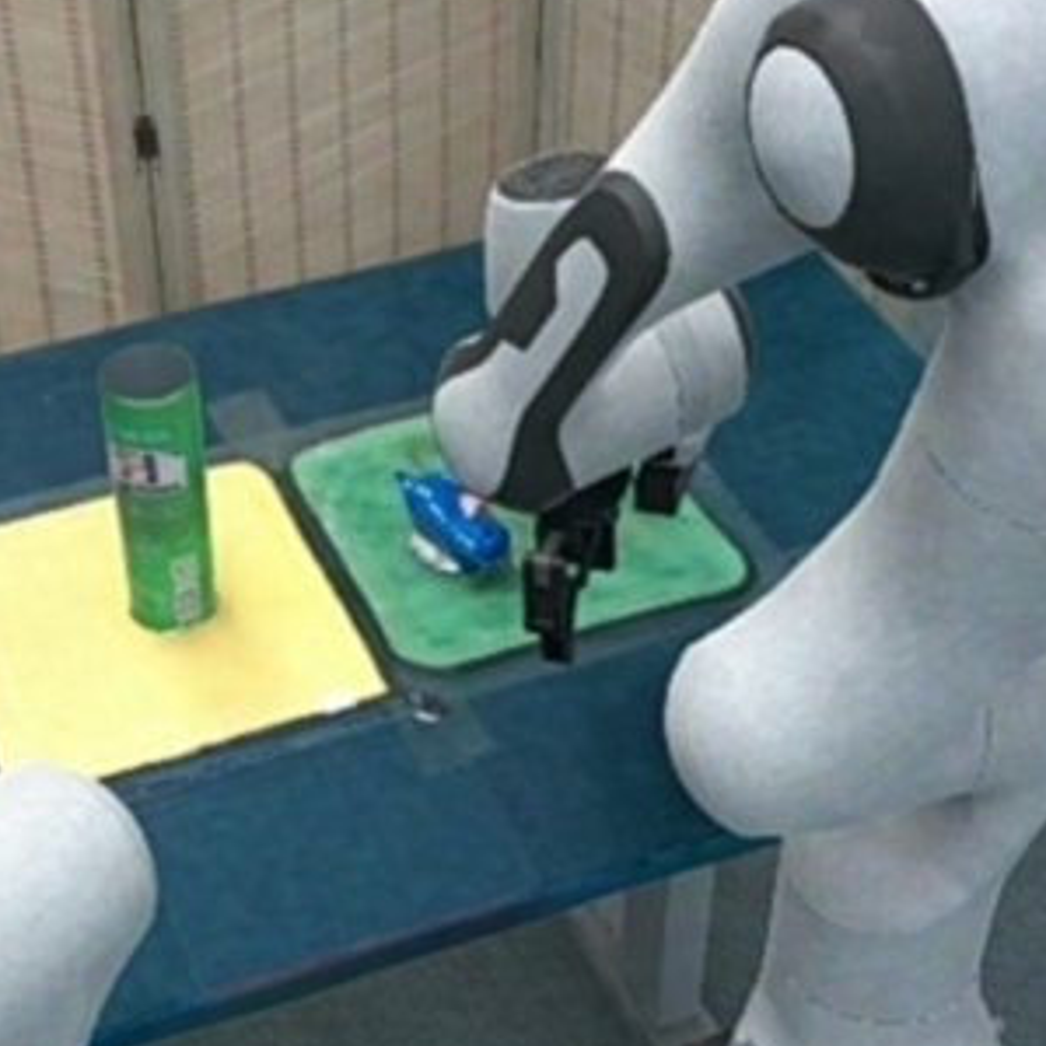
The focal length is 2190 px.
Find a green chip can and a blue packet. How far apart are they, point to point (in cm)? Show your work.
Green chip can: at (166, 505), depth ≈ 150.9 cm
Blue packet: at (470, 547), depth ≈ 158.6 cm
Offset across the image ≈ 21.5 cm
Depth offset = 158.6 - 150.9 = 7.7 cm
Total distance = sqrt(offset across the image^2 + depth offset^2) = sqrt(21.5^2 + 7.7^2) = 22.8 cm
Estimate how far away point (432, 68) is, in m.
2.175
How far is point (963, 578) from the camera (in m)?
0.898
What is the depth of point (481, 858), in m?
1.422
